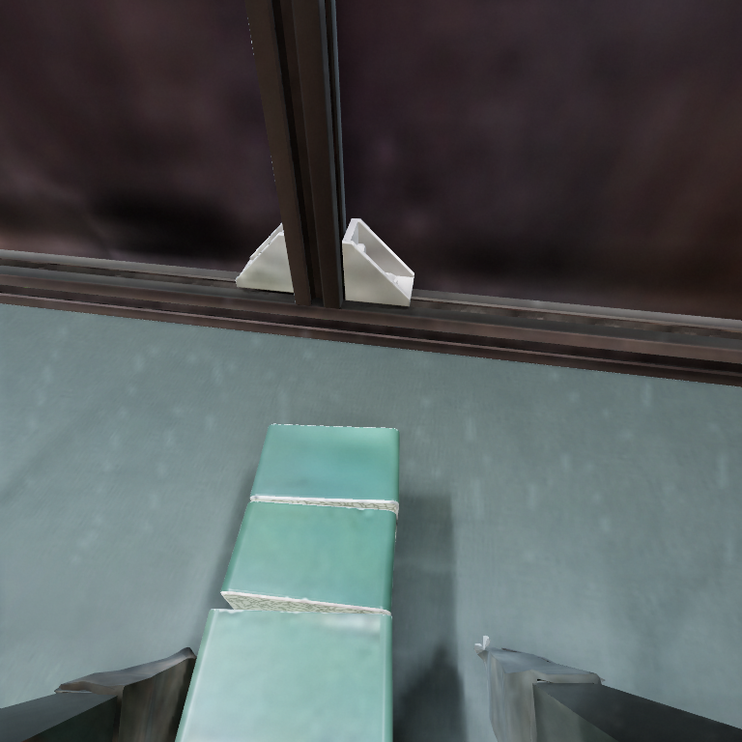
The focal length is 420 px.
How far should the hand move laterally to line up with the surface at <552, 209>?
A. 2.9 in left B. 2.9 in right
B
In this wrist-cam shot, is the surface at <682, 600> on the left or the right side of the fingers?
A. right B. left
A
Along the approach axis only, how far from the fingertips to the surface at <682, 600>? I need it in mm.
22 mm.
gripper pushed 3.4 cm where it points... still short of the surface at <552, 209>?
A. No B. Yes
B
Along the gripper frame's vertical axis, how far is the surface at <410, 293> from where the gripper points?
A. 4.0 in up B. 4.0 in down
A
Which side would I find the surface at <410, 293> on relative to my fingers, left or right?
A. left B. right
B
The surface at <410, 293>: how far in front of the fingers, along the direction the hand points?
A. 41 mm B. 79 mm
B
